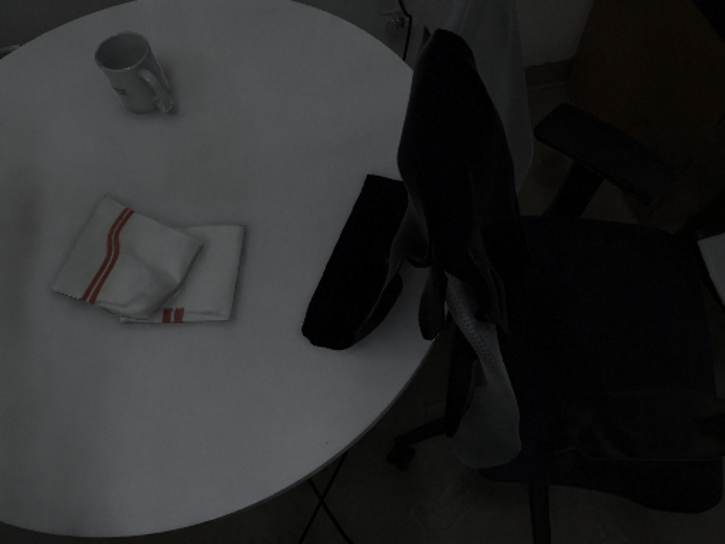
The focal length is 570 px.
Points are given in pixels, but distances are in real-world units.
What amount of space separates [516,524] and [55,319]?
106.7 cm

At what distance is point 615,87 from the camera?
1.559 metres

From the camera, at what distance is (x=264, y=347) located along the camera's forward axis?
74.7cm

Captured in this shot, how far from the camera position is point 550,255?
107.1cm

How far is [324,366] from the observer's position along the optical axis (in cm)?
73.1

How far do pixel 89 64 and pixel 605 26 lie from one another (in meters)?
1.283

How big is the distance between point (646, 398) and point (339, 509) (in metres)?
0.802

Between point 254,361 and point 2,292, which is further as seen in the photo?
point 2,292

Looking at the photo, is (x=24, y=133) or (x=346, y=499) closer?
(x=24, y=133)

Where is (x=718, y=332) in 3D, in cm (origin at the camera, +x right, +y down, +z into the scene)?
(92.0, 15.5, 147.5)

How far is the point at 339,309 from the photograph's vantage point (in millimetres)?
758

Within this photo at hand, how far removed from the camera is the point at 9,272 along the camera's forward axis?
818 mm

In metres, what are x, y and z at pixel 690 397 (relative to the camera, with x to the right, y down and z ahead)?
(0.462, 0.176, 0.804)

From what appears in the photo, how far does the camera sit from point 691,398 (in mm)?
803

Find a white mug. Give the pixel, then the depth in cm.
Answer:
(129,53), 91.4 cm

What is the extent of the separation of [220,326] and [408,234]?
1.152 ft

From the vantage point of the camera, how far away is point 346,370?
2.385 feet

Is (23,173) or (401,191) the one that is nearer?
(401,191)

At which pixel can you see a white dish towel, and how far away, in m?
(170, 274), 0.768 m
